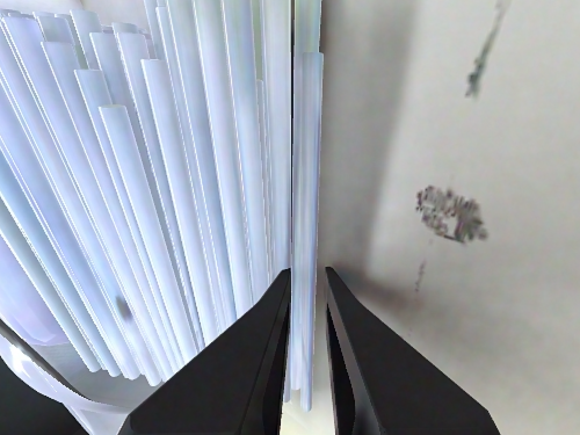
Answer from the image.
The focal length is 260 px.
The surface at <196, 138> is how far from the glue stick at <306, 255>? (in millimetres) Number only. 63
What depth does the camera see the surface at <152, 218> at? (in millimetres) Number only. 115
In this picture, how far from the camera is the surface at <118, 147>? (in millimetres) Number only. 97
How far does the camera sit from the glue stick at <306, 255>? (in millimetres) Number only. 114
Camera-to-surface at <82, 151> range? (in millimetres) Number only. 106
